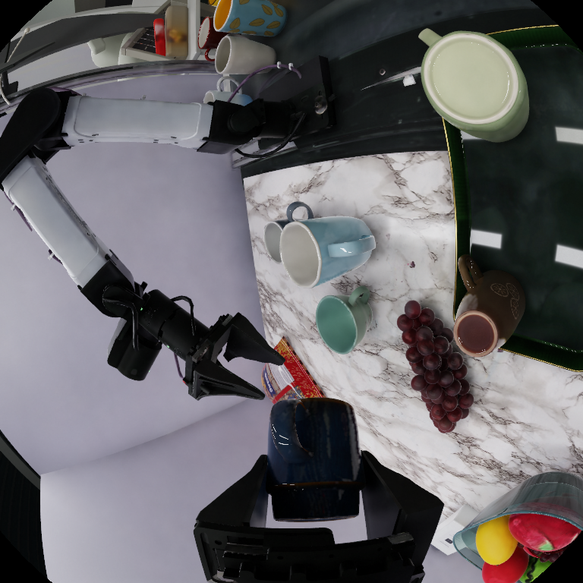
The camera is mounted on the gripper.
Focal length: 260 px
wrist-cam vertical offset from the gripper's centerline to the light blue mug located at <310, 260> (centimetres)	up 20
wrist-cam vertical offset from the gripper's centerline to the dark red grapes located at <415, 332> (centimetres)	up 10
the dark red grapes located at <415, 332> horizontal side vs hand	right
